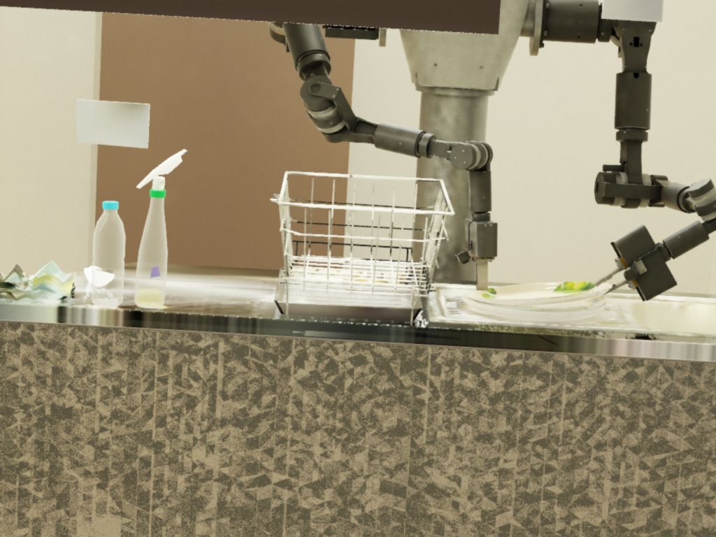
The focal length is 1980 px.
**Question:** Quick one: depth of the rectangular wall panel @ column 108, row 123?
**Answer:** Depth: 3.91 m.

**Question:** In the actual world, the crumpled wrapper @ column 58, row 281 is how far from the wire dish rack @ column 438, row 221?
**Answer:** About 0.82 m.

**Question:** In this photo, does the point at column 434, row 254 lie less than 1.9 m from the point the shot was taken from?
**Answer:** no

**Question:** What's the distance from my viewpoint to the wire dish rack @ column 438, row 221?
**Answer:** About 4.23 m.

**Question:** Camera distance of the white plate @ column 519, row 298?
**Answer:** About 4.24 m.

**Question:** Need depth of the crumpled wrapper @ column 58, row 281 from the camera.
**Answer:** Looks like 3.98 m.

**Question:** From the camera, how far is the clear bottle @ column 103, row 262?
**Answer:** Close to 3.97 m.

